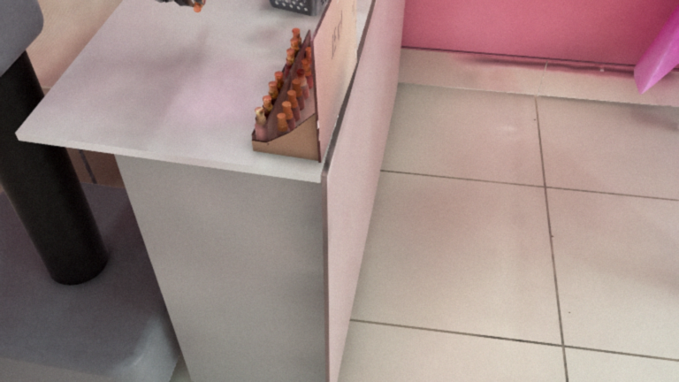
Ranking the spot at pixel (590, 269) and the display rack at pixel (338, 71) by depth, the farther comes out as the spot at pixel (590, 269).
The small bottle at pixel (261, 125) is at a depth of 0.9m.
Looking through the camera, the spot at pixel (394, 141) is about 2.1m away.
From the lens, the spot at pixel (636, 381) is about 1.5m away.
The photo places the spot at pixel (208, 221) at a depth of 1.0m.
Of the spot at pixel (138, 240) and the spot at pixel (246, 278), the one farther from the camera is the spot at pixel (138, 240).
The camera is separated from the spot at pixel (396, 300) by 1.6m.
